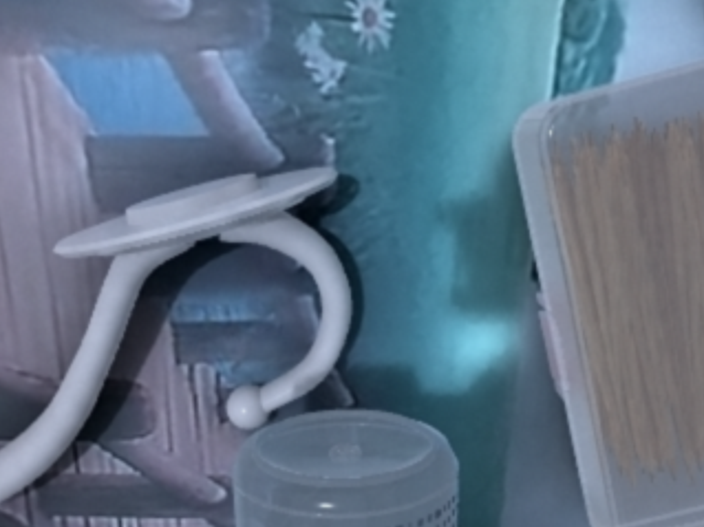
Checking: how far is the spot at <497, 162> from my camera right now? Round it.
0.14 m or so.
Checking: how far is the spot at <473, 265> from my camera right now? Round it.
0.14 m or so.
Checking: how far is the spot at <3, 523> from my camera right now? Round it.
0.15 m or so.
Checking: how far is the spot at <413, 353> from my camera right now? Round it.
0.14 m or so.
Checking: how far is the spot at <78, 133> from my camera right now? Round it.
0.14 m or so.
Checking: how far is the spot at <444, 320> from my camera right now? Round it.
0.14 m or so.
